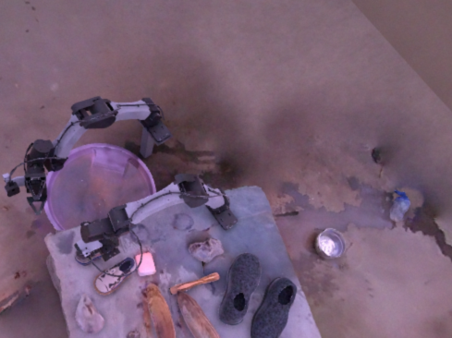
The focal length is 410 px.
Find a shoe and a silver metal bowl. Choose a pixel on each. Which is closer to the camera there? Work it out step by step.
Shoe: at (250, 267), depth ≈ 156.3 cm
Silver metal bowl: at (332, 247), depth ≈ 208.6 cm
Compare the depths: 156.3 < 208.6
Answer: shoe
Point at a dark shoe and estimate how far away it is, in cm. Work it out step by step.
Position in the image: (273, 298)
Opposite edges: (258, 306), (287, 319)
Span in the image = √((287 − 258)² + (319 − 306)²) = 32 px
True span ≈ 12.0 cm
Depth = focal length × true span / span in the image = 410 × 12.0 / 32 = 153.8 cm
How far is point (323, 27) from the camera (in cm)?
253.1
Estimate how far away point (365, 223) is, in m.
2.17
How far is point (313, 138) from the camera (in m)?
2.27
